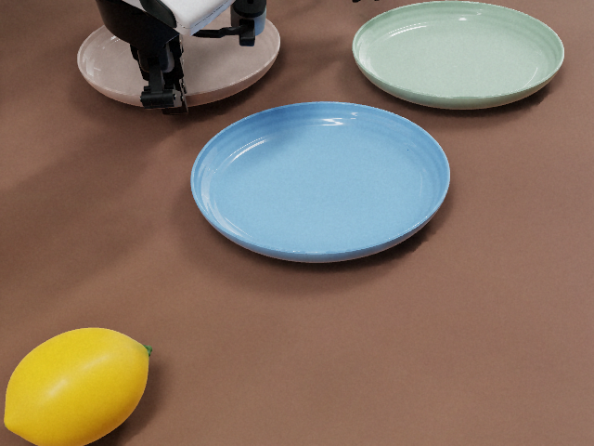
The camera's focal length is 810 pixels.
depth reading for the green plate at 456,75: 31 inches
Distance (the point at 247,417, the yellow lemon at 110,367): 4 inches
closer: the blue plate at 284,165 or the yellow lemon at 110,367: the yellow lemon
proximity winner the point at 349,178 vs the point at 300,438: the point at 300,438
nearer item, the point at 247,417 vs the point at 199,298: the point at 247,417
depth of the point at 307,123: 28 inches
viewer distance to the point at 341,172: 26 inches
